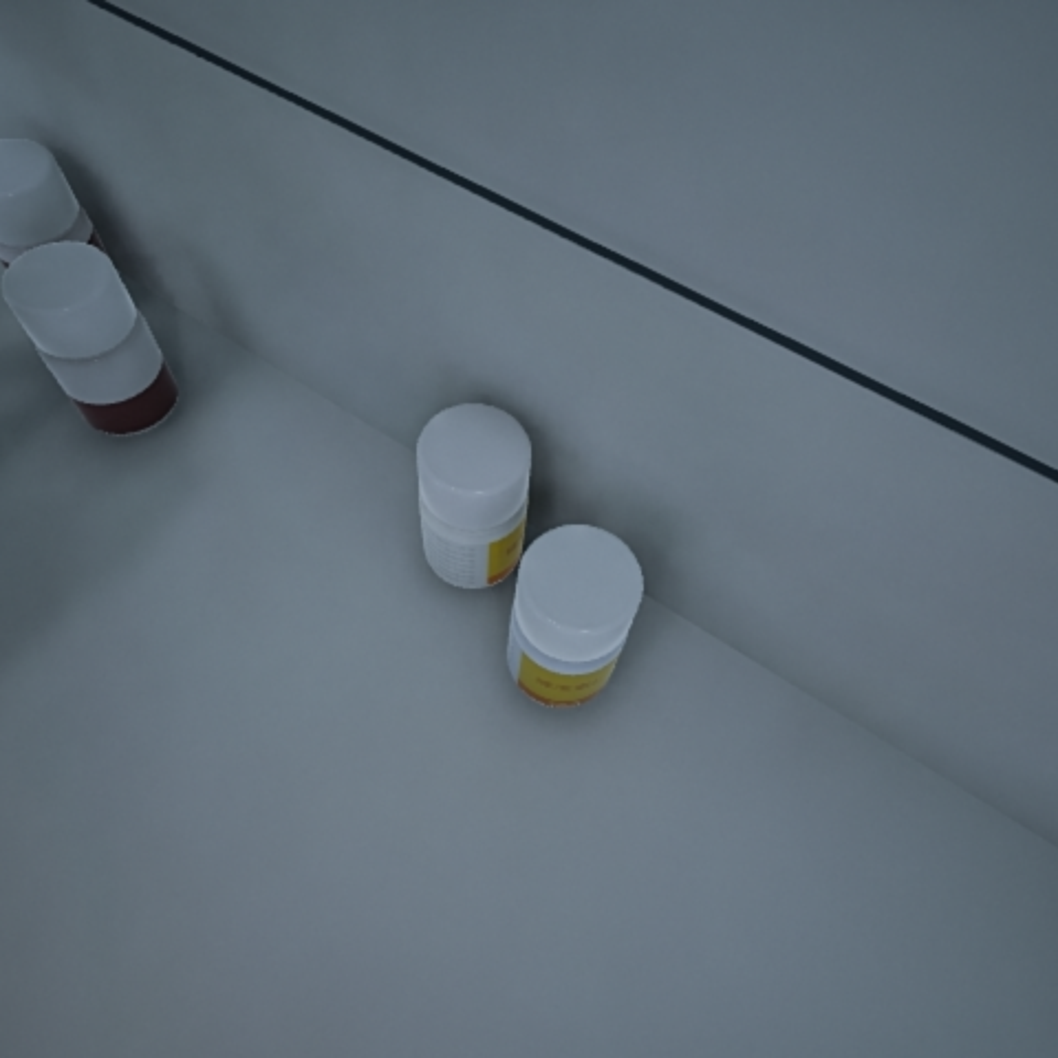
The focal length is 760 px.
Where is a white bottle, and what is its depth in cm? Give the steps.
Position in the image: (455, 563)
Edge pixels: (423, 539), (522, 543)
Apparent span = sqrt((522 - 423)**2 + (543 - 539)**2) = 99 px
Real span ~ 2.8 cm
Depth = focal length * real span / apparent span = 760 * 2.8 / 99 = 21.5 cm
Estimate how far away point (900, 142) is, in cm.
9.8
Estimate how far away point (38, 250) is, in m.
0.215
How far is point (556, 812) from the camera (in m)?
0.200
